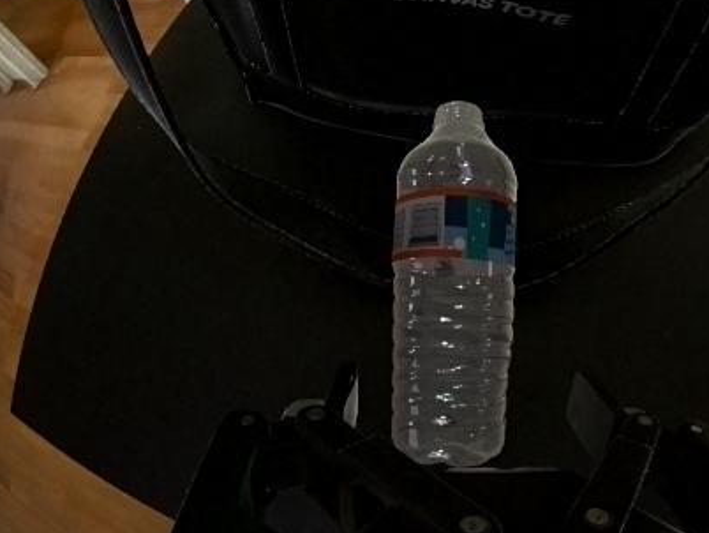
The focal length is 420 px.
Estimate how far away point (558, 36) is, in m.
0.155
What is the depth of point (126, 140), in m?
0.271
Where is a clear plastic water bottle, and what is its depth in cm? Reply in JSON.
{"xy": [468, 179], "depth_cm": 18.8}
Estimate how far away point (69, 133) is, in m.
0.754
